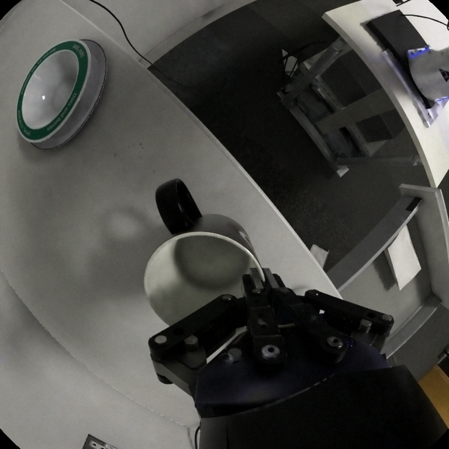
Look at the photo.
[INFO] TCP correction for the white bowl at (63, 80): Left 29 cm, then up 27 cm
